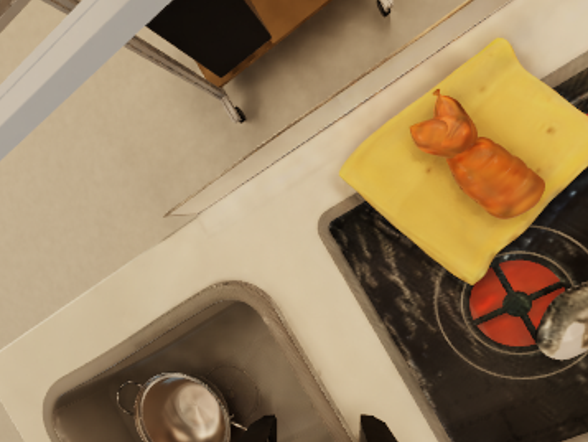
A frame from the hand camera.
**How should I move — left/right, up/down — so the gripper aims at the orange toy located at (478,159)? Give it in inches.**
3.2in to the right / 5.5in up

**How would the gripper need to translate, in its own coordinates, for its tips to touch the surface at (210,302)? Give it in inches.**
3.0in to the left / 2.1in up / 2.7in forward

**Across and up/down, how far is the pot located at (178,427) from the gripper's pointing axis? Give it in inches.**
5.6in to the left / 3.7in down

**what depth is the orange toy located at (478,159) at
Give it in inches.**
approx. 6.6in

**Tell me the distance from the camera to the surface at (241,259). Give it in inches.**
approx. 9.1in

